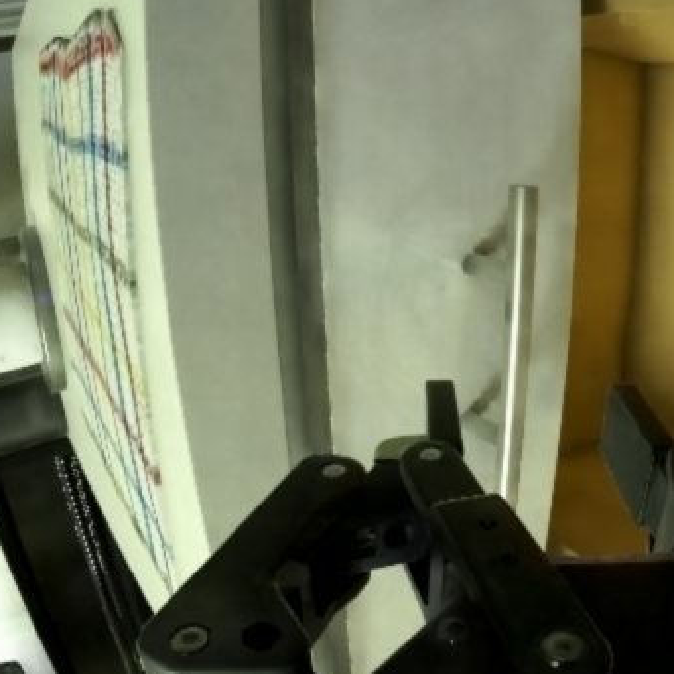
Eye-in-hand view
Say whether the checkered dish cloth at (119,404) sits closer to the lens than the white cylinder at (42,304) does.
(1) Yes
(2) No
(1) Yes
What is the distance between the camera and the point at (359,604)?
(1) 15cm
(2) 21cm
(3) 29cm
(3) 29cm
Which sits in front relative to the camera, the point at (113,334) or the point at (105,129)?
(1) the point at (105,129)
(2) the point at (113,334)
(1) the point at (105,129)
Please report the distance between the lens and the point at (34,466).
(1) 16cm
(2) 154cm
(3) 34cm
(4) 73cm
(4) 73cm
